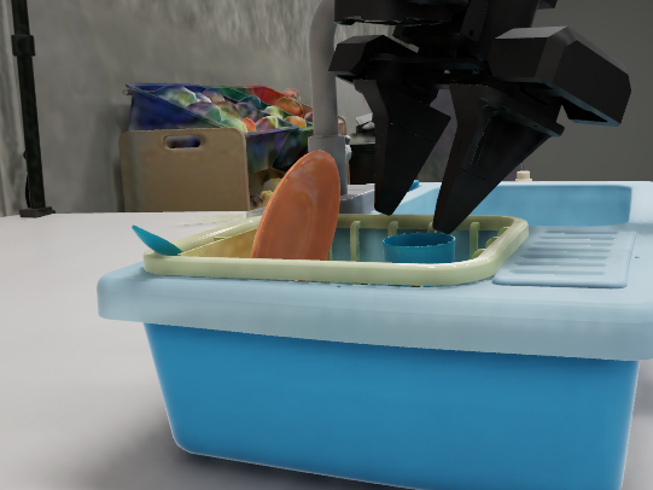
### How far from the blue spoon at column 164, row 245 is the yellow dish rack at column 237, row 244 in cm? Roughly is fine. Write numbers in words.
Six centimetres.

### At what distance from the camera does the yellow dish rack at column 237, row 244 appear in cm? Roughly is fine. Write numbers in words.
Forty centimetres.

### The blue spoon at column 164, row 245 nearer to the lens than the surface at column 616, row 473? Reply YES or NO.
NO.

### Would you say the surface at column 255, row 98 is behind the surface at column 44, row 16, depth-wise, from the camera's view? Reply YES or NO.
YES.

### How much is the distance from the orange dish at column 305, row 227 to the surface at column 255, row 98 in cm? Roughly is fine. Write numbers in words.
One hundred sixty-eight centimetres.

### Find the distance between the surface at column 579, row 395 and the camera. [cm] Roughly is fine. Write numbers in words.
Twenty-eight centimetres.

